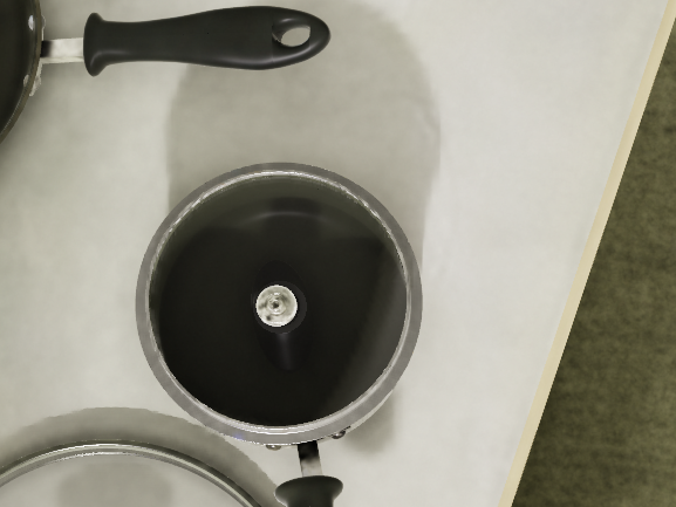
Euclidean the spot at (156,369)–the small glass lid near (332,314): 0.10 metres
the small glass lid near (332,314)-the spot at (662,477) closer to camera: The small glass lid near (332,314)
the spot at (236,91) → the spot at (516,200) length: 0.17 metres
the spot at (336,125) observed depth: 1.38 metres
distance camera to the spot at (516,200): 1.37 metres
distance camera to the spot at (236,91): 1.39 metres
